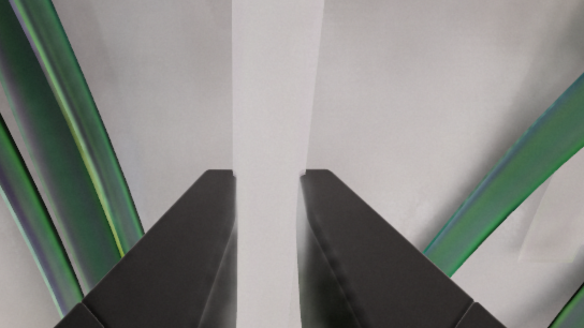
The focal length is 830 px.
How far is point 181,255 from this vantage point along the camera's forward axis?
0.081 metres

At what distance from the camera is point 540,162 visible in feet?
0.421

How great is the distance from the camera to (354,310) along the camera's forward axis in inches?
2.86

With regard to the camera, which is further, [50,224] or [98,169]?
[50,224]

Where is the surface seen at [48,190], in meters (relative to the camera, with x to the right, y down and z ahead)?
(-0.039, 0.004, 0.134)

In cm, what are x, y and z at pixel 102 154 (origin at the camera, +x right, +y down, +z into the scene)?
(-2.7, -0.1, 11.9)

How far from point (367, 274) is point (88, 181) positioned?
0.067m

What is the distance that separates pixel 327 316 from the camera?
0.085m

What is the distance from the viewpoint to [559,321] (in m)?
0.166

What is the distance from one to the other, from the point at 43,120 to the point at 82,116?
13 millimetres

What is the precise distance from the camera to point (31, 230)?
0.129 metres

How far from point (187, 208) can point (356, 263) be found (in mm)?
22

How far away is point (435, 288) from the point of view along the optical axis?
76 mm

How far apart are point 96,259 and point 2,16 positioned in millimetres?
59

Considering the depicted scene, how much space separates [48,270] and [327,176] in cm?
5.9

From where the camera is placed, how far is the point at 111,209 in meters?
0.124

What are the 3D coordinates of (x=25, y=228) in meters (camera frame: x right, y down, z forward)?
(-0.041, 0.010, 0.126)

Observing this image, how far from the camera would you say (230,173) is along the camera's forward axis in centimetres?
10.3
